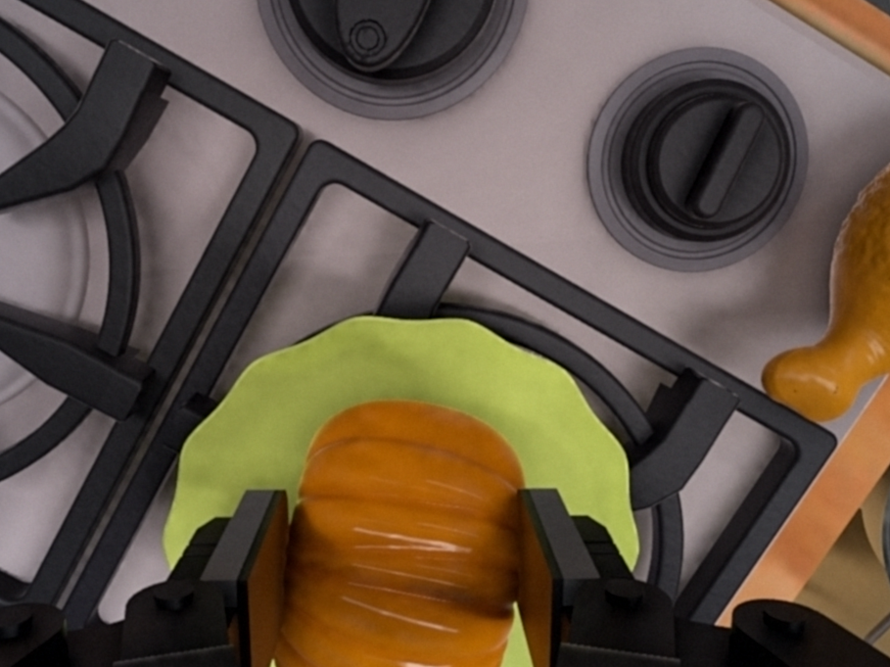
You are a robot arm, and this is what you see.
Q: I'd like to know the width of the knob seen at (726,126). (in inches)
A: 2.1
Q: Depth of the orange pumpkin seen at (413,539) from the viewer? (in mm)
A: 141
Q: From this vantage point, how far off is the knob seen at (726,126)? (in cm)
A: 18.6
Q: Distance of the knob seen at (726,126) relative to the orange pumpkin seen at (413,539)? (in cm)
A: 11.3
